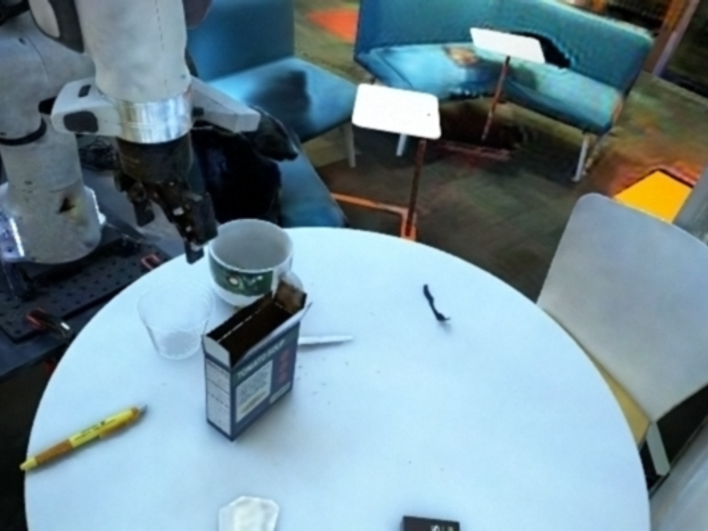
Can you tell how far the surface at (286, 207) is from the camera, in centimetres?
212.8 centimeters

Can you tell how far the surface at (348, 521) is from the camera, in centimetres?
65.8 centimeters

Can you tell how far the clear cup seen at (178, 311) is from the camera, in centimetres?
82.4 centimeters

